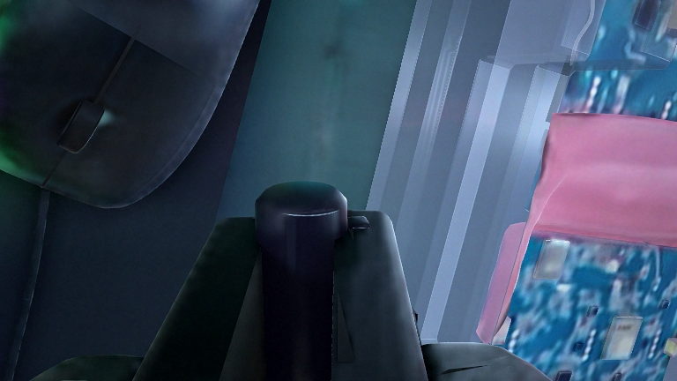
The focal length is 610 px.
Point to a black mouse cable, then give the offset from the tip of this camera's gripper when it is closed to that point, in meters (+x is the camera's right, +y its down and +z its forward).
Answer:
(22,327), offset (-0.090, 0.029, 0.104)

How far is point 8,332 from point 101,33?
0.10 metres

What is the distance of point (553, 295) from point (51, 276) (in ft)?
0.56

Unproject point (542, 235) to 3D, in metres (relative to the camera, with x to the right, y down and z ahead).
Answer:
(0.071, 0.016, 0.210)

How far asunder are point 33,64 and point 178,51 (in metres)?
0.03

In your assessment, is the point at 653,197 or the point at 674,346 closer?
the point at 653,197

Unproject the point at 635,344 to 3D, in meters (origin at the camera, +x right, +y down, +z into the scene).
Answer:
(0.122, 0.063, 0.251)

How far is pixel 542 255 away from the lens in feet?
0.69

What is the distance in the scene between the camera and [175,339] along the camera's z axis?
0.151 ft

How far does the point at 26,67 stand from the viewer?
14.3 centimetres

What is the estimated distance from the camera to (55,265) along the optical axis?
0.605 ft

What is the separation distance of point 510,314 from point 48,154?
156 mm

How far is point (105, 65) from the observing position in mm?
145

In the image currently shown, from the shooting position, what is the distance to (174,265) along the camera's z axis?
0.20m

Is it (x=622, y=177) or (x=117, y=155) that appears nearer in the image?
(x=117, y=155)

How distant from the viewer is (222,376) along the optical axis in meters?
0.04

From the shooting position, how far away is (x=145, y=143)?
16.0 centimetres

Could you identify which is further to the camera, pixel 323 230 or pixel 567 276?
pixel 567 276
